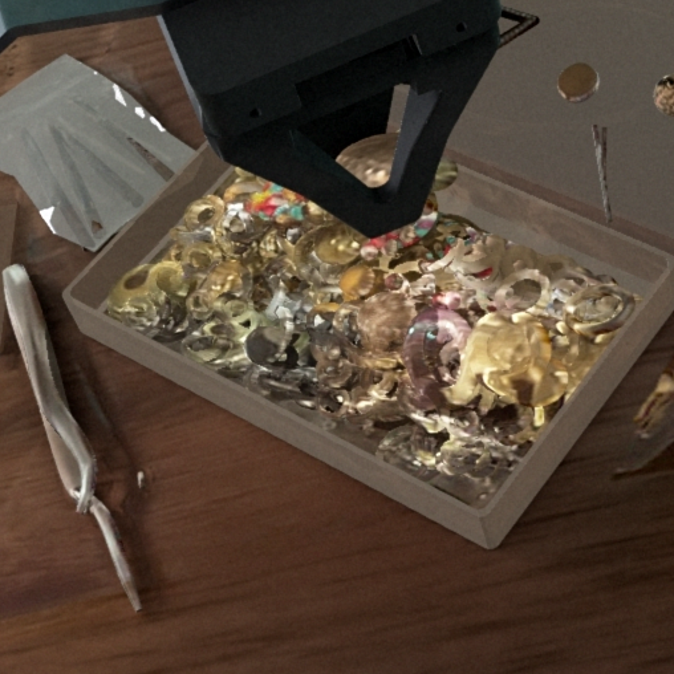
Q1. Please report the distance between the lens and the point at (573, 466). Measure in m.
A1. approximately 0.504 meters

Q2. camera to the large steel tweezers located at (48, 389) distance pls
Measure in m.
A2. approximately 0.540 meters

Q3. Could you estimate how far the point at (39, 365) is from the camera, in m?
A3. approximately 0.547 meters

